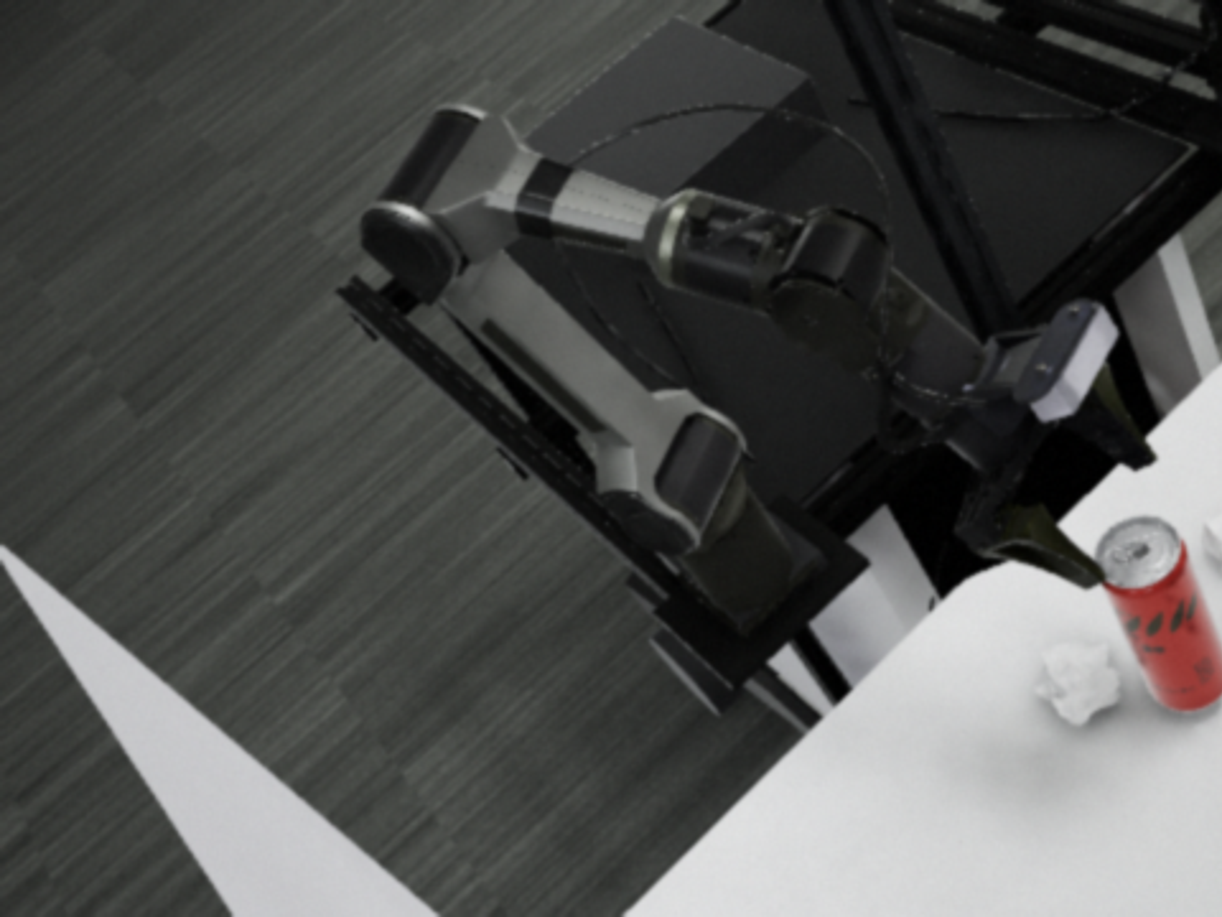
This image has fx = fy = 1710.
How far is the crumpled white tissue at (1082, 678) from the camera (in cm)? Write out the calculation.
True size: about 4.9 cm
Opposite edges: (1044, 697), (1107, 666)
Size in pixels = sqrt((1107 - 1044)^2 + (697 - 666)^2) = 70 px
Distance = focal length * true size / size in pixels = 1710 * 4.9 / 70 = 119.7 cm
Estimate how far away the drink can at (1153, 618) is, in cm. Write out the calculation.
True size: about 5.5 cm
Opposite edges: (1123, 630), (1206, 598)
Size in pixels = sqrt((1206 - 1123)^2 + (630 - 598)^2) = 89 px
Distance = focal length * true size / size in pixels = 1710 * 5.5 / 89 = 105.7 cm
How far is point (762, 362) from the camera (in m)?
1.537
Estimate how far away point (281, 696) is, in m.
2.639
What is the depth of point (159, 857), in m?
2.515
